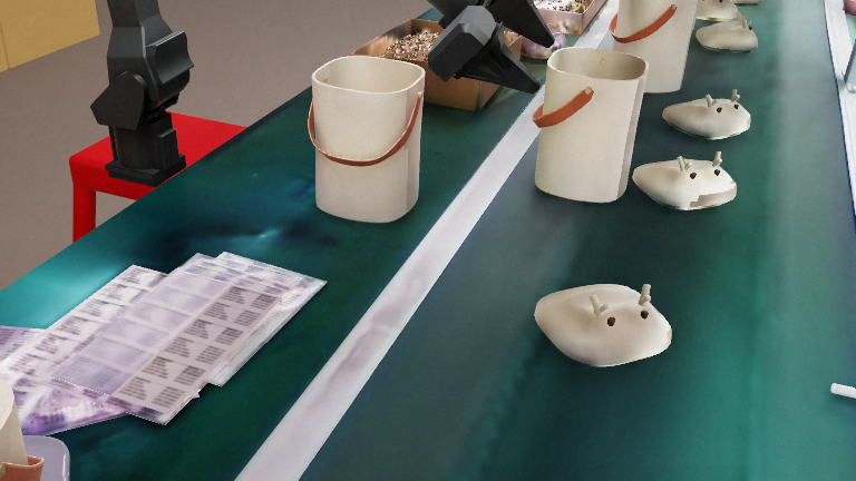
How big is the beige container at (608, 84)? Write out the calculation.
True span ≈ 17.5 cm
Edge pixels: (570, 199), (598, 49)
Apparent span = √((598 - 570)² + (199 - 49)²) = 153 px
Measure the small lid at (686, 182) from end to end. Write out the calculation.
True span ≈ 9.8 cm
Edge pixels: (641, 188), (731, 177)
Apparent span = √((731 - 641)² + (188 - 177)²) = 91 px
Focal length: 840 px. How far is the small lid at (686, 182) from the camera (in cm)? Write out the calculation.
Depth = focal length · true span / apparent span = 840 · 9.8 / 91 = 90.5 cm
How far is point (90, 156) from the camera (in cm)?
166.6
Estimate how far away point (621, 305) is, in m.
0.690
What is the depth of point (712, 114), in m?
1.095
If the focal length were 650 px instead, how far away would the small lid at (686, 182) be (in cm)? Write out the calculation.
Depth = focal length · true span / apparent span = 650 · 9.8 / 91 = 70.0 cm
